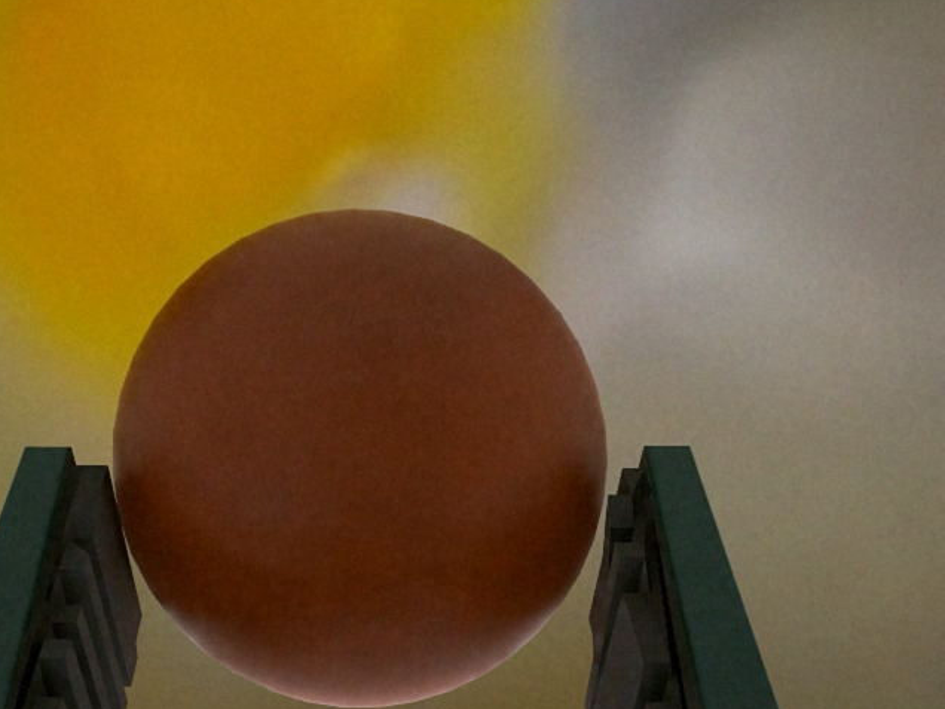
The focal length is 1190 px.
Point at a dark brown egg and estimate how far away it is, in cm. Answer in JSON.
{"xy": [437, 494], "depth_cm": 9.5}
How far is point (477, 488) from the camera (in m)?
0.096
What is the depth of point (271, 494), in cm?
9.5
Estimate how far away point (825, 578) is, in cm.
15.2
